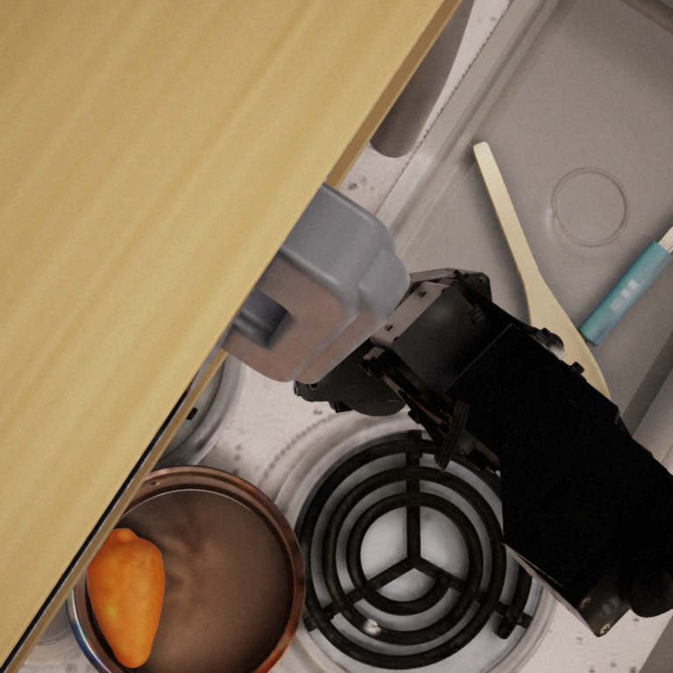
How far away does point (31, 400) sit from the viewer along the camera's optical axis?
11.33 inches

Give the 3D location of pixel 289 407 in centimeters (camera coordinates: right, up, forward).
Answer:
(-2.1, -3.1, 74.8)

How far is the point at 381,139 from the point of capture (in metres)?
0.632

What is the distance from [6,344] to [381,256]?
0.085m

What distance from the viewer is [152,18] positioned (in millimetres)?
300

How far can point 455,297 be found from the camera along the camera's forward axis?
1.788ft

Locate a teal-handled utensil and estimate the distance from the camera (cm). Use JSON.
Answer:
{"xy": [640, 277], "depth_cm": 83.4}

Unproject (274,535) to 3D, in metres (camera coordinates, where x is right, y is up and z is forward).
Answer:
(-0.026, -0.085, 0.725)

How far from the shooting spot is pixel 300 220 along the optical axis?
1.096 ft

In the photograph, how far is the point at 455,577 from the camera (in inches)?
28.88

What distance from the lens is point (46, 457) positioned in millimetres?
287

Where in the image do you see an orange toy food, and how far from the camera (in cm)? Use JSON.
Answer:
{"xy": [132, 565], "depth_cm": 68.8}

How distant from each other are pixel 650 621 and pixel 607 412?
29.3 cm

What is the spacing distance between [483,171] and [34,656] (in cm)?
31.7

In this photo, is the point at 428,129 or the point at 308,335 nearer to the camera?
the point at 308,335

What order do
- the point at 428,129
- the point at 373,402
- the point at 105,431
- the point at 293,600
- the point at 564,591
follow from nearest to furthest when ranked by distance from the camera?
1. the point at 105,431
2. the point at 564,591
3. the point at 373,402
4. the point at 293,600
5. the point at 428,129

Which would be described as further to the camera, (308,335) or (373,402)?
(373,402)

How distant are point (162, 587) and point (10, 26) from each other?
433 millimetres

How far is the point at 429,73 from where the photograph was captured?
58.6 centimetres
